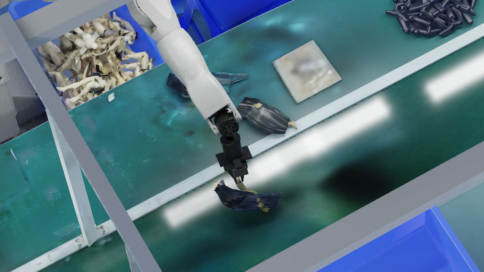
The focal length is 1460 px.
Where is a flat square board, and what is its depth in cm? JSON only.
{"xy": [299, 68], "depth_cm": 474.7}
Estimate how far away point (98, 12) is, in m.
3.85
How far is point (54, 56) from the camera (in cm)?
514.1
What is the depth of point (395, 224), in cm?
357.2
